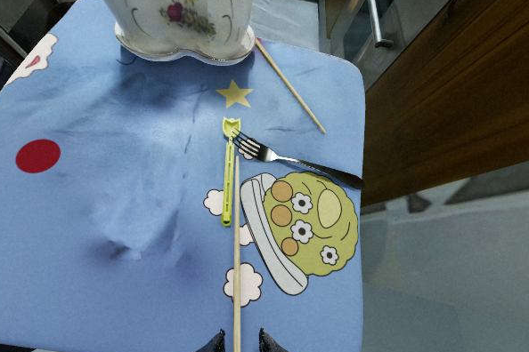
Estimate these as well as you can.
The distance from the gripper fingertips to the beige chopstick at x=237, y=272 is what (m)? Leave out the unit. 0.06
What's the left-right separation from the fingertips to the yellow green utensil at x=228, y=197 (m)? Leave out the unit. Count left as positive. 0.02
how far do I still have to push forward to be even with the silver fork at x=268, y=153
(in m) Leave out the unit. 0.08
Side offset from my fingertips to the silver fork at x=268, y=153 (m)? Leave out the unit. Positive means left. -0.03
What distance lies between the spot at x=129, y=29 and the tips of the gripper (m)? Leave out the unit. 0.35
